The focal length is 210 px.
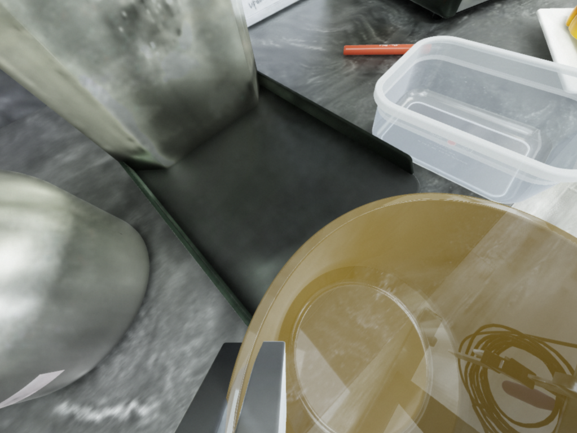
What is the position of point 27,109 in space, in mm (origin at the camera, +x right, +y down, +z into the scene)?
(-436, -179, 366)

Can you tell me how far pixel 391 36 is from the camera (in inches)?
13.73

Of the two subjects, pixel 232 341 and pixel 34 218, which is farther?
pixel 232 341

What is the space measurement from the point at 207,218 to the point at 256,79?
20.5 centimetres

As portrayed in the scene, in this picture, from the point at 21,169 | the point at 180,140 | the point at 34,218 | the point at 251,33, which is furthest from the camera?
the point at 251,33

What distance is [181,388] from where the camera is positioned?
0.168 meters

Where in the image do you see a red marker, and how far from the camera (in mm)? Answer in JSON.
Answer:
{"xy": [381, 50], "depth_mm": 322}

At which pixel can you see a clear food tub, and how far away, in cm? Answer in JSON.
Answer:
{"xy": [566, 114], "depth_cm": 20.2}

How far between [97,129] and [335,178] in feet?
0.781

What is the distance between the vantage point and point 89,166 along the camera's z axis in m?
0.295

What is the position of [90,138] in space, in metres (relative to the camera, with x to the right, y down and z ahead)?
(-0.199, -0.079, 0.218)

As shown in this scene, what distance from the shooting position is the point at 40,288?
0.128 meters

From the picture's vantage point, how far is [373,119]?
0.890ft

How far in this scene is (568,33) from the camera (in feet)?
0.943

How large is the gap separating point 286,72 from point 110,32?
9.44 inches

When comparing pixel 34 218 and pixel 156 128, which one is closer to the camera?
pixel 34 218

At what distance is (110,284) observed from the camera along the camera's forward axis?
170mm

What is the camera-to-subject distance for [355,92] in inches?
11.76
